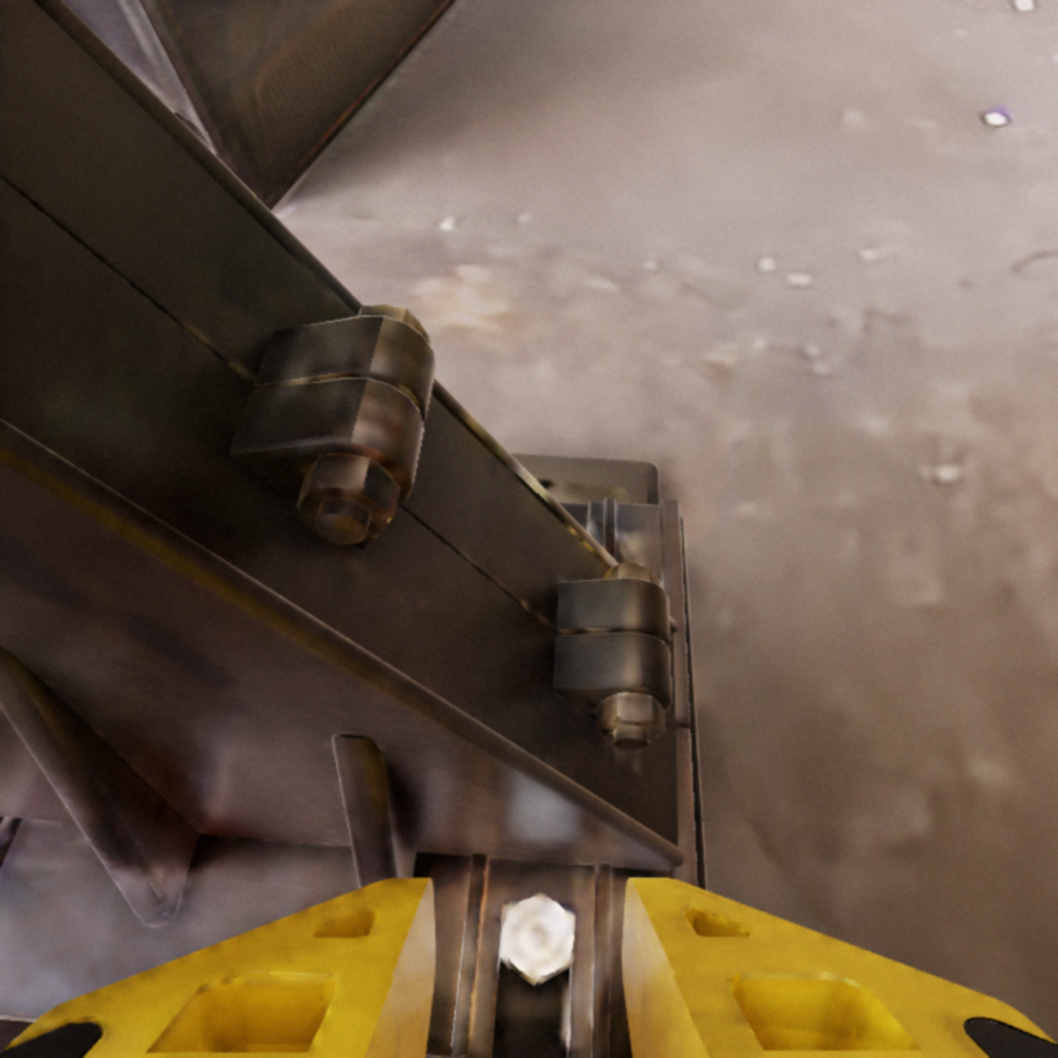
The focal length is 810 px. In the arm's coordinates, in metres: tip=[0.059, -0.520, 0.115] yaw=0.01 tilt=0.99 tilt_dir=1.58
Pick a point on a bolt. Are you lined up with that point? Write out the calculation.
Bolt: pixel (536, 931)
Spot straight below the gripper: (526, 955)
Offset right in the picture: about 0.002 m
Offset up in the picture: about 0.003 m
Picture right, in the arm's axes = (cos(yaw), sin(yaw)) = (cos(0.01), sin(0.01)) = (1.000, 0.010)
Picture up, in the arm's axes = (-sin(yaw), cos(yaw)) = (-0.010, 1.000)
Move = offset right * picture right + offset up * picture up = 0.002 * (1.000, 0.010) + 0.003 * (-0.010, 1.000) = (0.002, 0.003) m
Goal = tip + move = (0.059, -0.520) + (0.002, 0.003) = (0.061, -0.517) m
Length of the move = sqrt(0.002^2 + 0.003^2) = 0.004 m
Lined up (within 0.02 m)? 0.004 < 0.02, so yes
